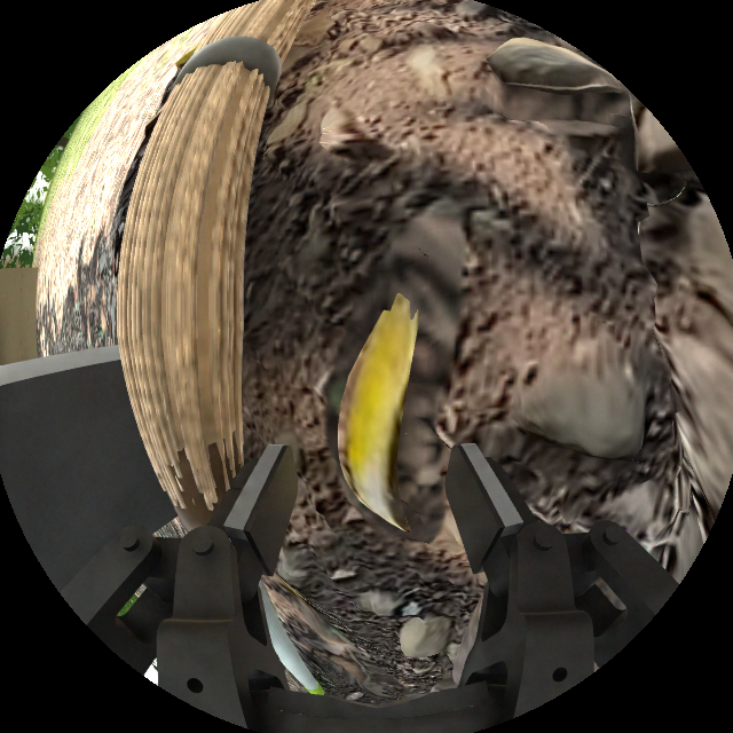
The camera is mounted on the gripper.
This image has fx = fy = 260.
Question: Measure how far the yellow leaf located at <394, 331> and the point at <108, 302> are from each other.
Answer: About 954 millimetres

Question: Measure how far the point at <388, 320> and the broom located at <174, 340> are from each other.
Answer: About 76 millimetres

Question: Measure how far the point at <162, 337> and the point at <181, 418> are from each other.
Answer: About 27 millimetres

